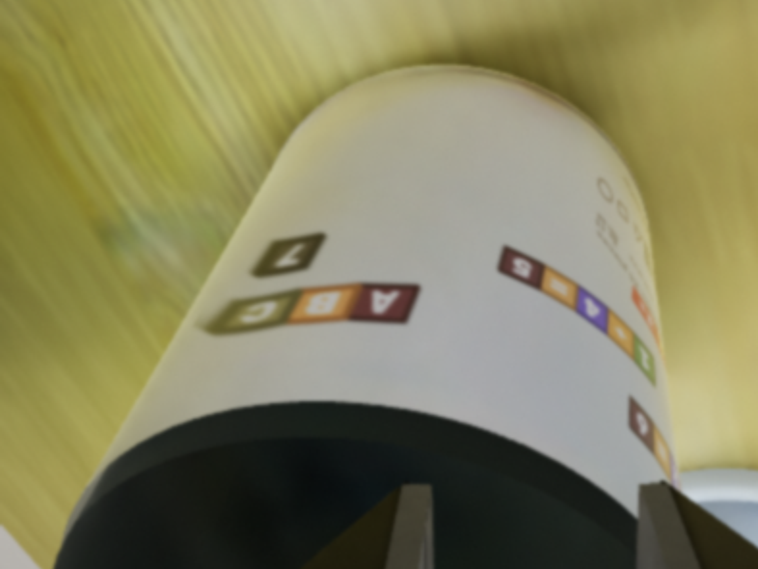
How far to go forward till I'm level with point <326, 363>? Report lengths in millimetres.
38
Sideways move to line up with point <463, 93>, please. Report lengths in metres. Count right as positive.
-0.021
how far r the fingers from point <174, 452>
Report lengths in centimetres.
9.0
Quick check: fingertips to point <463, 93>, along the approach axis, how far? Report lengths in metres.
0.193
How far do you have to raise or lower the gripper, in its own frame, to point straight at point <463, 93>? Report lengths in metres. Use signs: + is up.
0.085
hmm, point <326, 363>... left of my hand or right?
left
